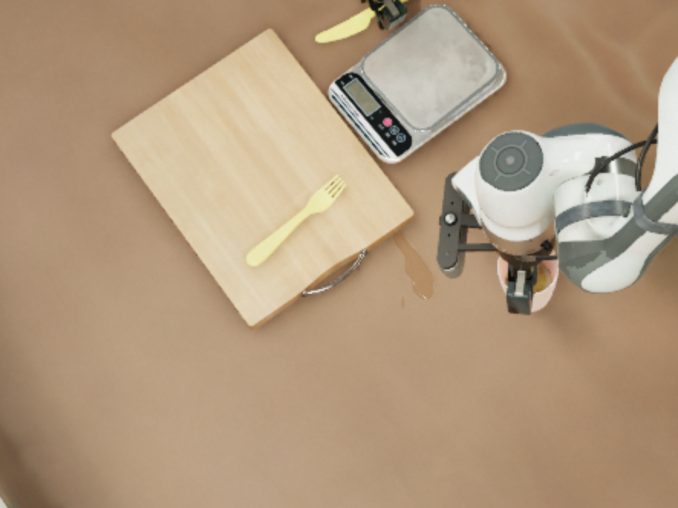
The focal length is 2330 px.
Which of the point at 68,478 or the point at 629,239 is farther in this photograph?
the point at 68,478

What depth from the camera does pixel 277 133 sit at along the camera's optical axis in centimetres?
303.3

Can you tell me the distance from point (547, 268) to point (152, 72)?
61.7 cm

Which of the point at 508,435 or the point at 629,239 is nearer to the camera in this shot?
the point at 629,239

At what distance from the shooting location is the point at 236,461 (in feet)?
9.525

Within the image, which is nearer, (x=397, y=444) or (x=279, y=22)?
(x=397, y=444)

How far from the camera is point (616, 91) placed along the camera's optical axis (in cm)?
302.5

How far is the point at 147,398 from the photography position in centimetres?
294.4

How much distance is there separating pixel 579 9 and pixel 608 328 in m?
0.444

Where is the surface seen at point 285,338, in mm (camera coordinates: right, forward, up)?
(-68, 2953, -108)

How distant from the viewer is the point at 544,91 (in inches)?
119.51

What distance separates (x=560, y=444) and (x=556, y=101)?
46.2 centimetres

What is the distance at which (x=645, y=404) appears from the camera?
287.5 cm

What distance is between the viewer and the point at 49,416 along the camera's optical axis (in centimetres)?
294.9

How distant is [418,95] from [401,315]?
0.960 feet

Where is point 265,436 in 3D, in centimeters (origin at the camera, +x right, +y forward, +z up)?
(-9.2, 291.0, -22.8)

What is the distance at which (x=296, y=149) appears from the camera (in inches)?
119.01
